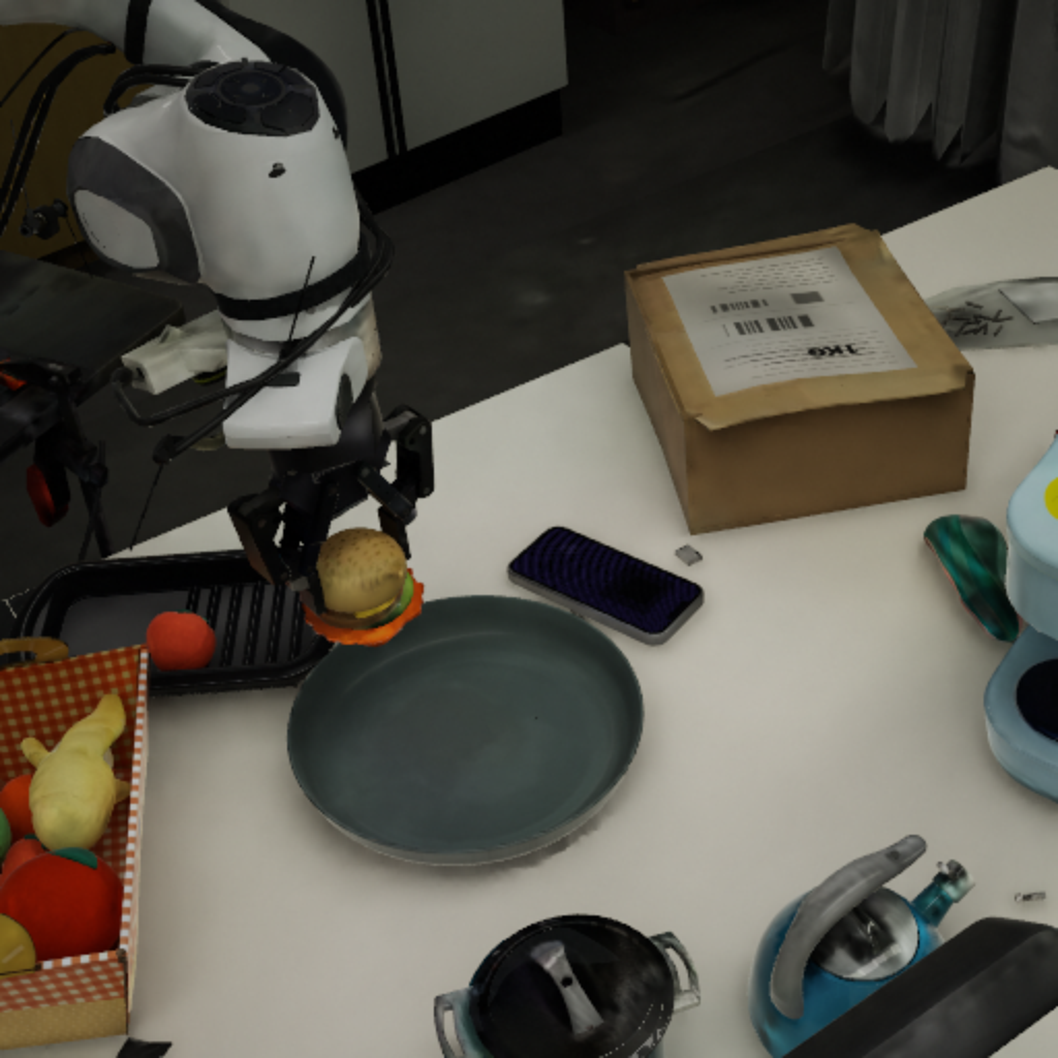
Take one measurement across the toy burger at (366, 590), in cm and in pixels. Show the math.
Actual size ≈ 7.6 cm
Opposite edges: (350, 644), (385, 533)
Size in the image = √((385 − 350)² + (644 − 533)²) = 116 px
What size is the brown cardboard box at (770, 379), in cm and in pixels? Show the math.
Actual size ≈ 27.3 cm
Opposite edges: (642, 401), (956, 348)
Size in the image = √((956 − 642)² + (401 − 348)²) = 318 px
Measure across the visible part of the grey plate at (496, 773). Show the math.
Actual size ≈ 24.5 cm
Opposite edges: (316, 806), (625, 655)
Size in the image = √((625 − 316)² + (806 − 655)²) = 344 px
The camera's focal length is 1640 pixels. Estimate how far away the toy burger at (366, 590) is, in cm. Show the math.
Depth = focal length × actual size ÷ size in the image = 1640 × 7.6 ÷ 116 = 107.4 cm
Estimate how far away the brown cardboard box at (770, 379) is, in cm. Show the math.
Depth = focal length × actual size ÷ size in the image = 1640 × 27.3 ÷ 318 = 140.8 cm
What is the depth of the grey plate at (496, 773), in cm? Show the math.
Depth = focal length × actual size ÷ size in the image = 1640 × 24.5 ÷ 344 = 116.8 cm
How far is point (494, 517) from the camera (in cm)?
137.7
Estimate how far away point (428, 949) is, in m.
1.04
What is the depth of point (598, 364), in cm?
154.4
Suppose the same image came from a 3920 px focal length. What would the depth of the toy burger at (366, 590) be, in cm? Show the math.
Depth = focal length × actual size ÷ size in the image = 3920 × 7.6 ÷ 116 = 256.8 cm
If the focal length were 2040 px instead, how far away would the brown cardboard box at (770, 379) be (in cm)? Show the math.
Depth = focal length × actual size ÷ size in the image = 2040 × 27.3 ÷ 318 = 175.1 cm
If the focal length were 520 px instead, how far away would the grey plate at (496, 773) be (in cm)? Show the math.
Depth = focal length × actual size ÷ size in the image = 520 × 24.5 ÷ 344 = 37.0 cm
